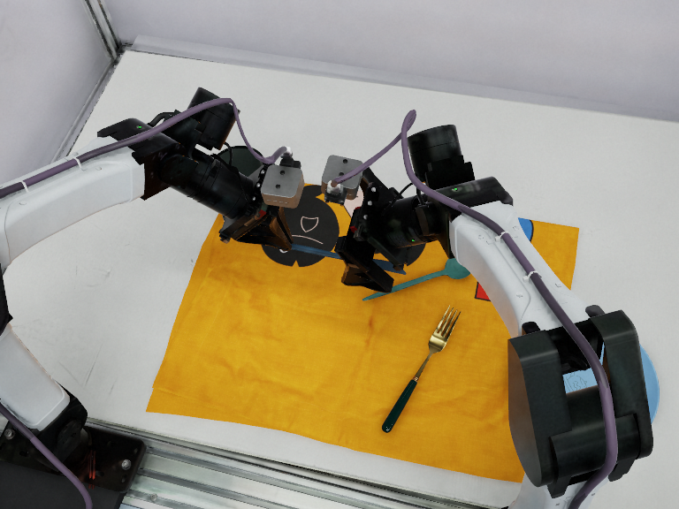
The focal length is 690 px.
The range from the camera to the fork at column 433, row 345 is 1.00 m.
The camera sees the point at column 517, row 44 at a depth of 1.16 m.
The range from the camera to the teal spoon at column 453, row 271 is 1.06 m.
Between the point at column 28, row 76 and the point at column 447, row 484, the greater distance from the camera belongs to the point at column 28, row 76.
Between the teal spoon at column 453, row 271 and the fork at column 433, row 345, the distance is 0.13 m.
Of the point at column 396, row 228 and the point at column 574, row 351, the one farther from the camera is the point at column 396, row 228.
In this image, the depth of the point at column 342, row 363 is roughly 1.00 m.
In camera coordinates, the point at column 458, row 92 has a depth of 1.25 m.
